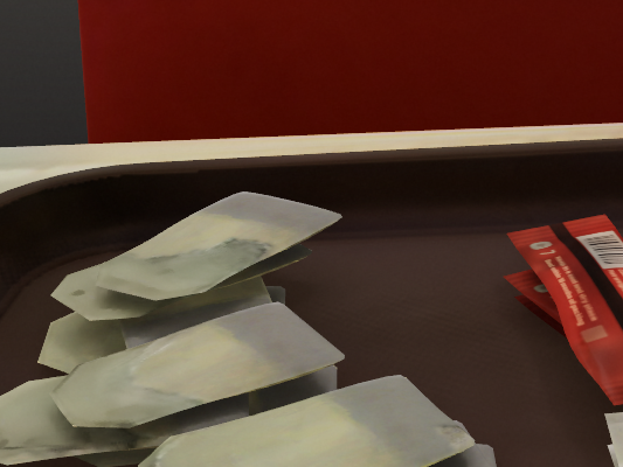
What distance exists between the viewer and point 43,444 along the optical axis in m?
0.373

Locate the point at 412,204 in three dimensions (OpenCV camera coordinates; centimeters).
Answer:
(2.8, -0.8, 48.0)

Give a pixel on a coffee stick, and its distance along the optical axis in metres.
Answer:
(615,335), 0.372 metres

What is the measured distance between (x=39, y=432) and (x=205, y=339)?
1.71 inches

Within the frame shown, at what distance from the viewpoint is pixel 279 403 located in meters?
0.387

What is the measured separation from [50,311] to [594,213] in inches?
5.85

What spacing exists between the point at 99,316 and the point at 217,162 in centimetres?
9.6

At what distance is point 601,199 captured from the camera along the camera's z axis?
470 millimetres

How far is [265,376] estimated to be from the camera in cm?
37.5

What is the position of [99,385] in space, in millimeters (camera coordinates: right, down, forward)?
(-47, 34, 382)

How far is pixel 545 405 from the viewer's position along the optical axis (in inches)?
15.06

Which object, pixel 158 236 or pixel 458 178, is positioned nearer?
pixel 158 236

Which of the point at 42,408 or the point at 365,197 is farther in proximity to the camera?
the point at 365,197

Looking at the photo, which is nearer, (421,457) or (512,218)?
(421,457)

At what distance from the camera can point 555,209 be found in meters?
0.472

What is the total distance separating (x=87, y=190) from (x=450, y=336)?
5.19 inches

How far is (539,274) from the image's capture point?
0.408m

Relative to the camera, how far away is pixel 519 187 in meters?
0.475
